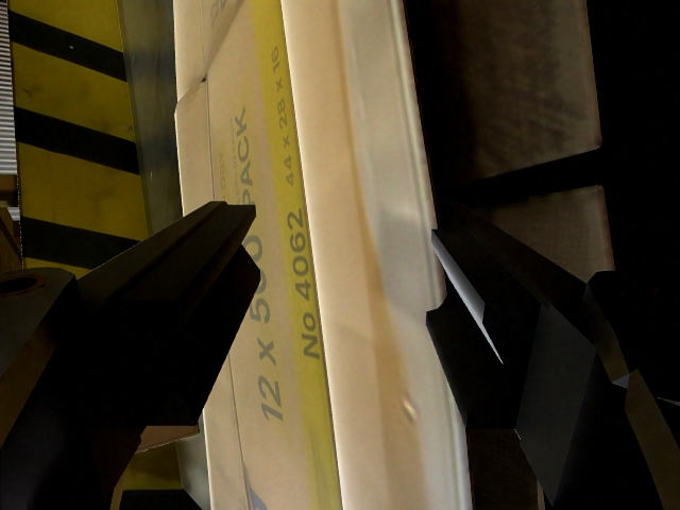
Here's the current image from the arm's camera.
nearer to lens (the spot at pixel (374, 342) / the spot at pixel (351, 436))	The spot at pixel (374, 342).
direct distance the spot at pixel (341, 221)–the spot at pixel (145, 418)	8.3 cm.
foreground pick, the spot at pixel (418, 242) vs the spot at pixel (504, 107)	The spot at pixel (418, 242).
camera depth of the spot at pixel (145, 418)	6.0 cm.
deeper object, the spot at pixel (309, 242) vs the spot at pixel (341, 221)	The spot at pixel (309, 242).
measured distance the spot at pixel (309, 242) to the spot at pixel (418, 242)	14.1 cm.
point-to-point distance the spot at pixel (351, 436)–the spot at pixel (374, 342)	5.2 cm.
